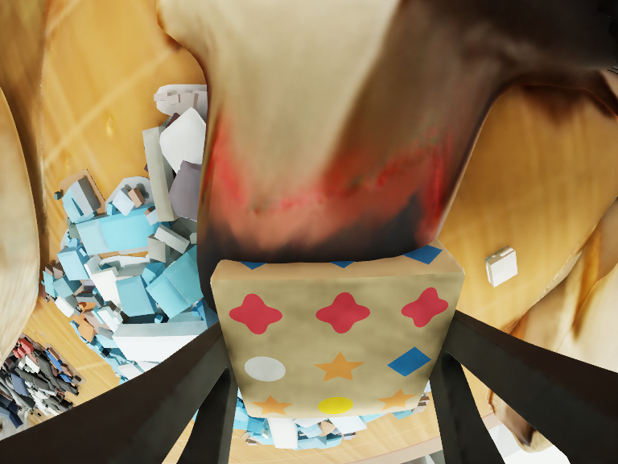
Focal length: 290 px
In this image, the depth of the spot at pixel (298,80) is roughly 59mm.
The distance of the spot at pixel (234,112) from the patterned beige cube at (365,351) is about 65mm.
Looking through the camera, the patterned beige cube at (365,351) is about 65mm away.
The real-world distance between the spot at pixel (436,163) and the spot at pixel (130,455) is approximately 80mm.
